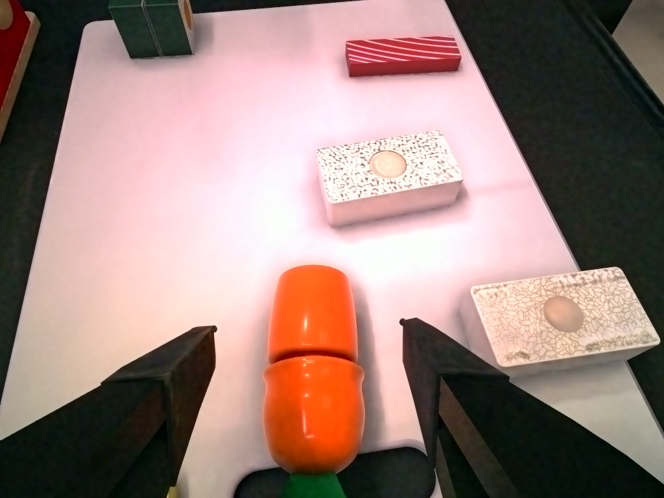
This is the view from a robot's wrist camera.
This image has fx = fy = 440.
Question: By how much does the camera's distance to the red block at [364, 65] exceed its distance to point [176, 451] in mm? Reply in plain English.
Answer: Looks like 192 mm.

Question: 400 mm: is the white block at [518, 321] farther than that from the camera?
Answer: Nope.

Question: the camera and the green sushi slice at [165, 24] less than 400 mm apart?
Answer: Yep.

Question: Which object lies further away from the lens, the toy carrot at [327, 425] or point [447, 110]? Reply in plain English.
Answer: Point [447, 110] is the more distant one.

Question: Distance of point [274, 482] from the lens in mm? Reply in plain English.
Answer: Around 178 mm.

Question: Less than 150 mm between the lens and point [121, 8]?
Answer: Nope.

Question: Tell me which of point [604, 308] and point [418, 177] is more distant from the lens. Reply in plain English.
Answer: Point [418, 177] lies farther out.

